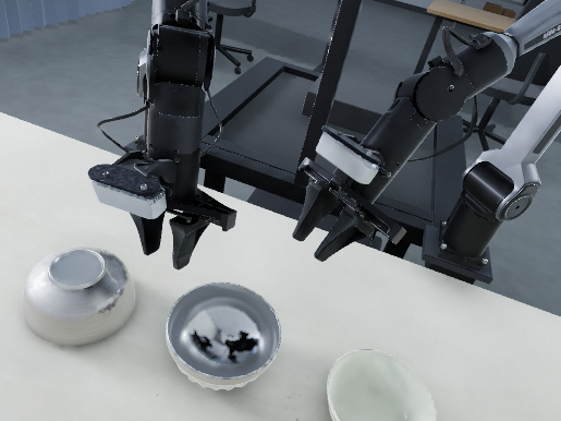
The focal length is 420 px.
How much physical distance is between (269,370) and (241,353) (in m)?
0.042

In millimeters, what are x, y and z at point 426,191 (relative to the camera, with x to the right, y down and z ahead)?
(337, -44, 992)

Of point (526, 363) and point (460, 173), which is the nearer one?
point (526, 363)

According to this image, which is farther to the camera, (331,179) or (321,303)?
(321,303)

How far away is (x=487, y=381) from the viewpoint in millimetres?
603

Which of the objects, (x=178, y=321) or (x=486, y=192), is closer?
(x=178, y=321)

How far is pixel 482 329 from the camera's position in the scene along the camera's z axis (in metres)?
0.679

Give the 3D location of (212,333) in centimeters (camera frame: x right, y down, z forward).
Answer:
(-8.9, 16.1, 55.7)

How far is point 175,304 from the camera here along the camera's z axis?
513 millimetres

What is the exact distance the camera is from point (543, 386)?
61.6cm

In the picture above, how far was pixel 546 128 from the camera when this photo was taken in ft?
1.994

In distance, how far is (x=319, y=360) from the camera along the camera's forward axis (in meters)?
0.573

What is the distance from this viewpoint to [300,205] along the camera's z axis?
1311 mm

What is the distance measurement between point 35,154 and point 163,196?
0.553 m

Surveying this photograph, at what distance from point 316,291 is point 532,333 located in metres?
0.356

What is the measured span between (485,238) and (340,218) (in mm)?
344

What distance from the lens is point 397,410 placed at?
1.730ft
